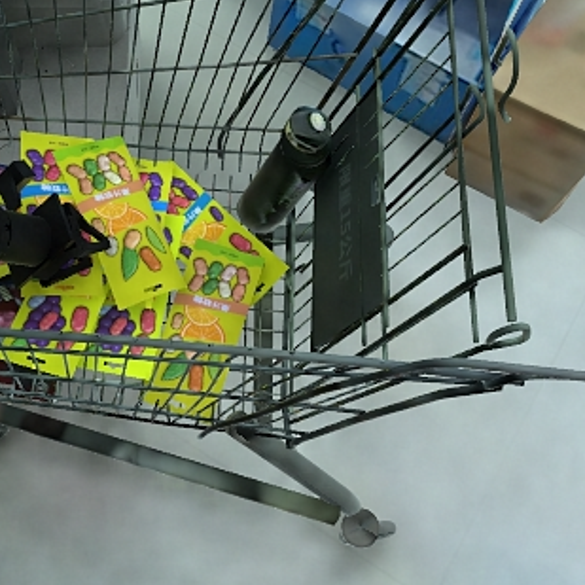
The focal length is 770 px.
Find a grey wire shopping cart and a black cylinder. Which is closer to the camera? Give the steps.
Grey wire shopping cart: pixel (339, 283), depth ≈ 85.4 cm
Black cylinder: pixel (265, 216), depth ≈ 103.0 cm
Compare the depths: 85.4 < 103.0
Answer: grey wire shopping cart
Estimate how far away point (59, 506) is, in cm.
132.6
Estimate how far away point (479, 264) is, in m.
1.56
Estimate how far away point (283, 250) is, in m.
1.55
